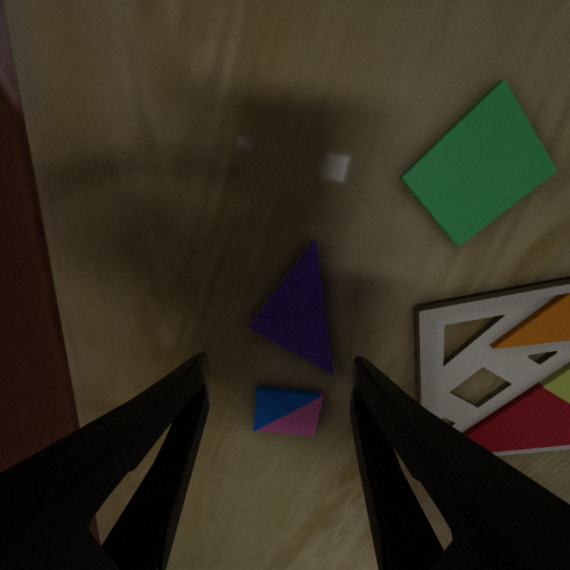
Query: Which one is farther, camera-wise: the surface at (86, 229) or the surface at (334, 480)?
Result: the surface at (334, 480)
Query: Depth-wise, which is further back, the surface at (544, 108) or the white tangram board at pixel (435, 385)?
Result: the white tangram board at pixel (435, 385)
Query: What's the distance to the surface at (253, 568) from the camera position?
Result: 27.7 centimetres
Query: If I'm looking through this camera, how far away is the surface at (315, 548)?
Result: 24.8 centimetres
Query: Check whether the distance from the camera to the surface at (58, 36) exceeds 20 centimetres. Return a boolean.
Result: false
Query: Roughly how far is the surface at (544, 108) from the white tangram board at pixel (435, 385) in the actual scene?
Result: 13.3 centimetres
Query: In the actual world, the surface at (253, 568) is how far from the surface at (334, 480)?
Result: 19.9 centimetres
